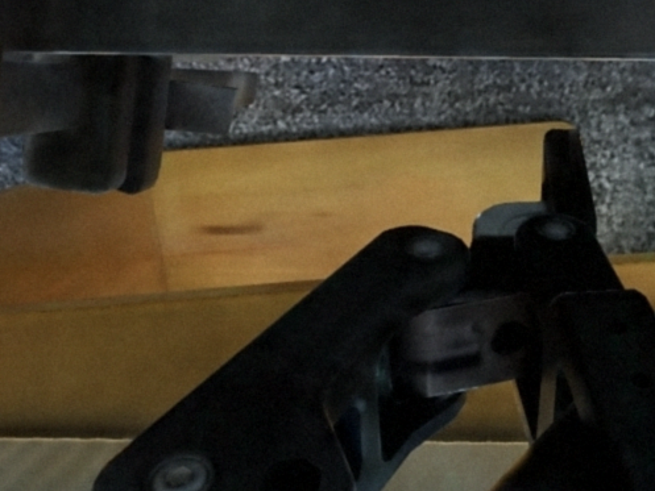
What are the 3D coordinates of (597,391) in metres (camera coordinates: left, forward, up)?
(-0.027, 0.088, -0.015)

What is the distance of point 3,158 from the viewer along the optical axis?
0.994 meters

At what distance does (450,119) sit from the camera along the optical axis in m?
0.932

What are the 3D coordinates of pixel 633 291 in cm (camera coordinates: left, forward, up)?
(-3.6, 10.3, -0.6)

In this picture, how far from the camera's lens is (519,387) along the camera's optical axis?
130 millimetres

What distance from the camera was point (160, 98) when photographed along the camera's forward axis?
0.272 m

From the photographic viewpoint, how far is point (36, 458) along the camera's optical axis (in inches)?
10.98

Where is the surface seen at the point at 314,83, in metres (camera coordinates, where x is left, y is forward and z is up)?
(0.012, 0.942, 0.169)

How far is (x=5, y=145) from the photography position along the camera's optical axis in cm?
99.1

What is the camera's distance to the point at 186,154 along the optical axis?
3.125ft

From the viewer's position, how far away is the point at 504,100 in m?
0.922

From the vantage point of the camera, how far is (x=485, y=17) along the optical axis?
7.65 inches
